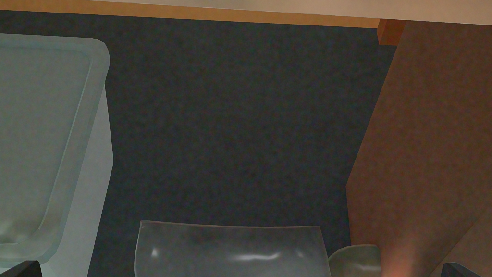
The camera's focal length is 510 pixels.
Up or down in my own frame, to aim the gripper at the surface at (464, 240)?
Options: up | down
down
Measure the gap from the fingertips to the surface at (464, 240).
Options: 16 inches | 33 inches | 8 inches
16 inches
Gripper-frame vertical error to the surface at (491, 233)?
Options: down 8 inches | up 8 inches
down 8 inches
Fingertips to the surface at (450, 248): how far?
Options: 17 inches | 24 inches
17 inches
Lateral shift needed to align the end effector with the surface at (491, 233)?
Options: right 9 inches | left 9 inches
right 9 inches
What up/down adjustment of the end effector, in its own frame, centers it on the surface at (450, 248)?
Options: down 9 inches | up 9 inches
down 9 inches
